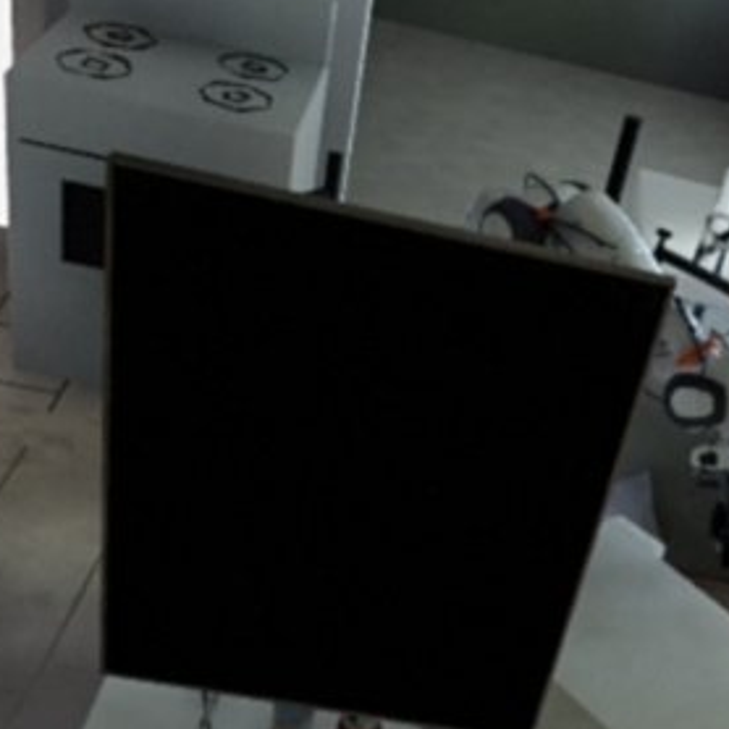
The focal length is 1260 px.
I'm trying to figure out if pixel (449,570) or pixel (709,725) is closer to the camera. Which?
Pixel (449,570) is closest.

How much distance separates the camera from pixel (148,538)?
1.25m, roughly.

How far away does pixel (200,533) sit from the point where this was shot?
Maybe 1.23m.

How far back from the lens is pixel (570,646)?
Estimated at 1.72m.

what is distance of pixel (478,580) to the camera
I'd say 1.22m.

Work out how far pixel (200,533) is from pixel (709,725).
Straight line: 0.80m.

Depth to pixel (706,292), please.
Its depth is about 3.09m.

